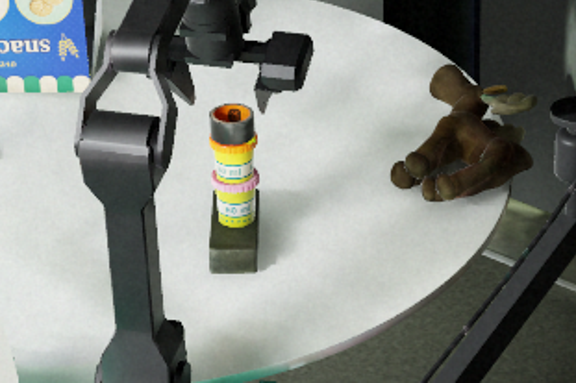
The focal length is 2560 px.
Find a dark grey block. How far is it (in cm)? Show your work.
Position in the image: (225, 254)
Edge pixels: (209, 231), (258, 231)
Apparent size = 258 - 209 = 49 px
Actual size ≈ 5.2 cm
Depth = focal length · actual size / apparent size = 2560 · 5.2 / 49 = 271.7 cm
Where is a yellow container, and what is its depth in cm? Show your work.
Position in the image: (230, 167)
Edge pixels: (214, 166), (253, 166)
Apparent size = 253 - 214 = 39 px
Actual size ≈ 4.1 cm
Depth = focal length · actual size / apparent size = 2560 · 4.1 / 39 = 269.1 cm
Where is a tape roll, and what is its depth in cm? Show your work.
Position in the image: (241, 128)
Edge pixels: (209, 124), (255, 124)
Apparent size = 255 - 209 = 46 px
Actual size ≈ 4.7 cm
Depth = focal length · actual size / apparent size = 2560 · 4.7 / 46 = 261.6 cm
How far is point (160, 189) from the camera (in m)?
2.831
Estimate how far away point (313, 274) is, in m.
2.666
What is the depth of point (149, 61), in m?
2.293
